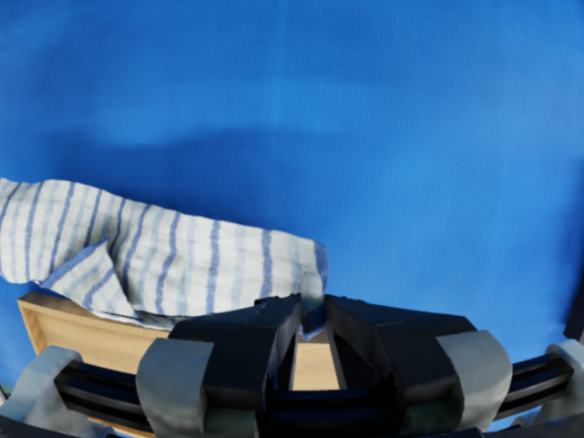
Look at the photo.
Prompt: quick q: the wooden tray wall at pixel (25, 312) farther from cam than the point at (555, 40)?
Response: yep

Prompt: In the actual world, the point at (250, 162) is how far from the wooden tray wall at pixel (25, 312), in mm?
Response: 309 millimetres

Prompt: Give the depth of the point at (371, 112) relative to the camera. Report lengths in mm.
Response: 204 millimetres

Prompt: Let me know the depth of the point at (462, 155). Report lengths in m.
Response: 0.204 metres

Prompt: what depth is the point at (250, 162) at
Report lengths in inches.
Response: 8.6 inches

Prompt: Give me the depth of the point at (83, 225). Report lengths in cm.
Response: 18.7 centimetres

